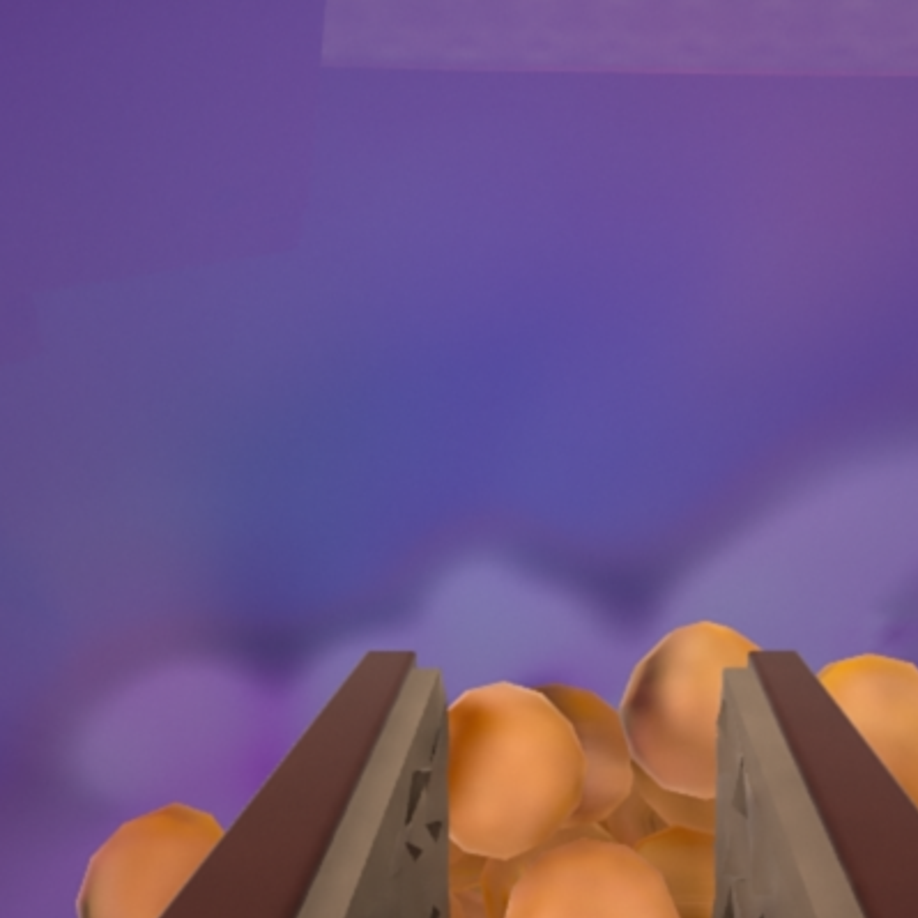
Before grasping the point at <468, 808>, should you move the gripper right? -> Nope.
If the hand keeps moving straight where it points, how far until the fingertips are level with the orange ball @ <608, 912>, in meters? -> 0.019 m.
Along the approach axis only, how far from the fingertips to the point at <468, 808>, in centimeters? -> 2.8 cm.
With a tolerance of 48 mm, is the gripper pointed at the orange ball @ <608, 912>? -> Yep.
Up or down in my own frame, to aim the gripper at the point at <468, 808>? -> Down.
